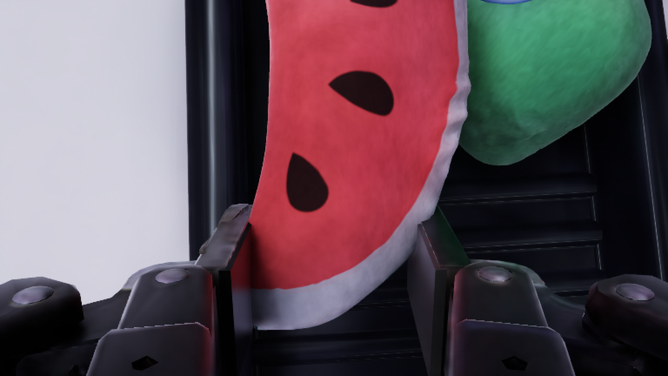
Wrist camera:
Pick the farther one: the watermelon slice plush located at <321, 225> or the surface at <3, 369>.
watermelon slice plush located at <321, 225>
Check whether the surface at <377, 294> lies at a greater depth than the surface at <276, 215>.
yes
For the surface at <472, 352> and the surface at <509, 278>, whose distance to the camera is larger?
surface at <509, 278>
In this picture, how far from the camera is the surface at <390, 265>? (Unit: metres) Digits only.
0.114
